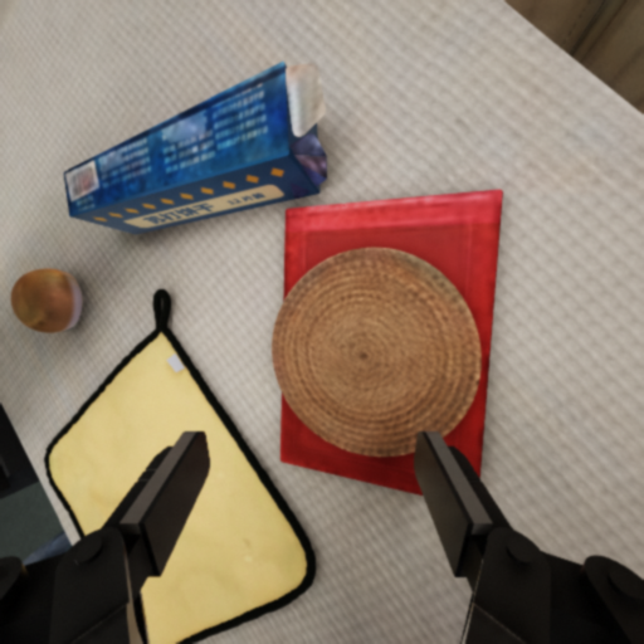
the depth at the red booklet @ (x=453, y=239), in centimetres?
18.1 cm
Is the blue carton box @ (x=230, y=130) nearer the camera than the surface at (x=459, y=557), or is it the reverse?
The surface at (x=459, y=557)
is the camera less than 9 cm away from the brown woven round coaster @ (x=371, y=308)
No
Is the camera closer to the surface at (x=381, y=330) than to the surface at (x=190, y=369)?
Yes
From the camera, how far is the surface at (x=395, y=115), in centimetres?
19.7 cm
